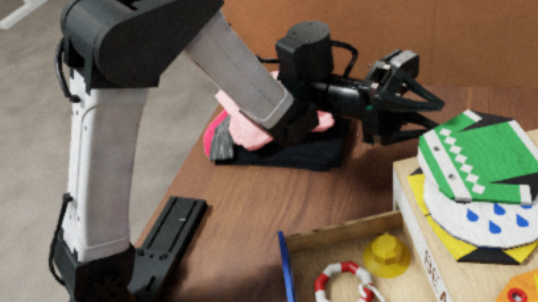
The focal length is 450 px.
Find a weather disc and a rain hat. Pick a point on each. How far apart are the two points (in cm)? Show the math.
Weather disc: pixel (456, 214), depth ≈ 48.5 cm
Rain hat: pixel (393, 257), depth ≈ 58.0 cm
Gap in the image plane ≈ 9.0 cm
Depth gap = 58.0 − 48.5 = 9.5 cm
Straight-line distance = √(gap in the image plane² + depth gap²) = √(9.0² + 9.5²) = 13.1 cm
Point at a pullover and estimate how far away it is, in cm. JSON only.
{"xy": [479, 149], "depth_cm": 54.1}
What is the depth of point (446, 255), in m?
0.464
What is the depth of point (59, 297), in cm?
147.5
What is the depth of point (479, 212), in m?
0.483
